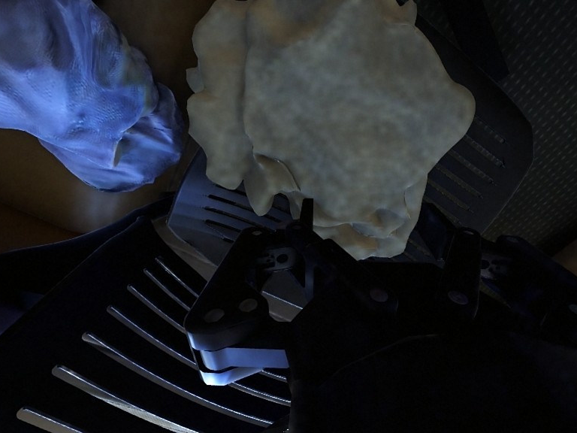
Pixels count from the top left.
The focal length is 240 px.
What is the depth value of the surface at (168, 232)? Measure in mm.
822 mm

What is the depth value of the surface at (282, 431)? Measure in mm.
94 mm

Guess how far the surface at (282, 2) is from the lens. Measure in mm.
206 mm

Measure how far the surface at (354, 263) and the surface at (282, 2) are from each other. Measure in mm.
230 mm

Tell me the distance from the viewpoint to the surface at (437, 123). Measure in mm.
204 mm

